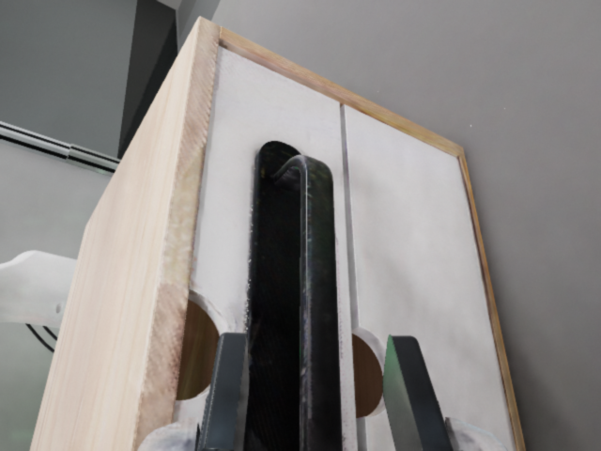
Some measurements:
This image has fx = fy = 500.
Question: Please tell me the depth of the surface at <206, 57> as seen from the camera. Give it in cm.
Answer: 25.5 cm

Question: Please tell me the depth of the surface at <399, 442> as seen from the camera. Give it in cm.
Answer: 12.1 cm

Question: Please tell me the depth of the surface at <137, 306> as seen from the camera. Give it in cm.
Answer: 20.4 cm

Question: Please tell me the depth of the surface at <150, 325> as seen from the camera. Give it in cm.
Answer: 18.1 cm

